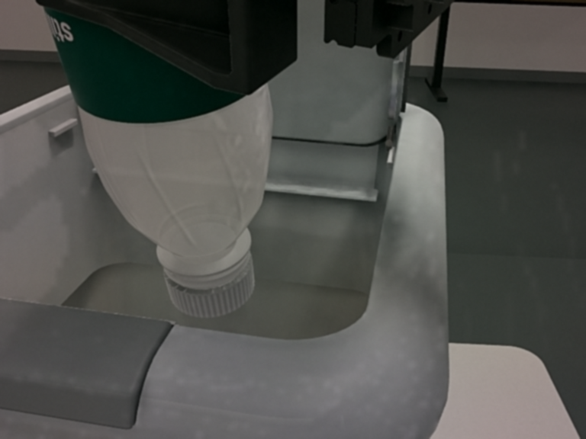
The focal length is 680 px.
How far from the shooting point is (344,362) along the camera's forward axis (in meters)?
0.135

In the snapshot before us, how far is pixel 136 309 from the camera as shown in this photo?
0.395 metres

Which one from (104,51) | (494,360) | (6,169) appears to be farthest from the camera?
(494,360)

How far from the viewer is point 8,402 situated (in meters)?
0.133

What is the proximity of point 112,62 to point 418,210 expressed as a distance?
0.322 feet

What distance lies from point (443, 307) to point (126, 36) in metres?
0.099

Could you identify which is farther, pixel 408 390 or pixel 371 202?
pixel 371 202

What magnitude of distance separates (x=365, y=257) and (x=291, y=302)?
51 mm

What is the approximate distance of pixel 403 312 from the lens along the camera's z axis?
15.3 centimetres

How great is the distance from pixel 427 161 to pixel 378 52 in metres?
0.112

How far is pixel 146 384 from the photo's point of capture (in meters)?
0.131

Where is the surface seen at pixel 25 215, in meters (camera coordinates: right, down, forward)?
(-0.117, -0.002, 0.299)

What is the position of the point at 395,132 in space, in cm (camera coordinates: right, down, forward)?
(4.7, -4.0, 31.4)

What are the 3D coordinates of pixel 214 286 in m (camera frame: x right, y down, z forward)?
(-0.029, 0.025, 0.254)

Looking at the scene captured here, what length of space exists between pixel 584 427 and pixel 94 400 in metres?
1.847

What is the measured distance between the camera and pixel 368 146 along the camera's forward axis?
0.327 meters

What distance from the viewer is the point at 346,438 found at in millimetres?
126

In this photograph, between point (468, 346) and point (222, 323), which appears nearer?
point (222, 323)

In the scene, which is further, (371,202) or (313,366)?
(371,202)

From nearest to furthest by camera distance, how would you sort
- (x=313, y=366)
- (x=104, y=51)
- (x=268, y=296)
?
(x=313, y=366), (x=104, y=51), (x=268, y=296)

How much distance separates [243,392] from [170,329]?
0.080ft

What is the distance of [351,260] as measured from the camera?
1.163 feet

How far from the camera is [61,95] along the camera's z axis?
32.0 cm
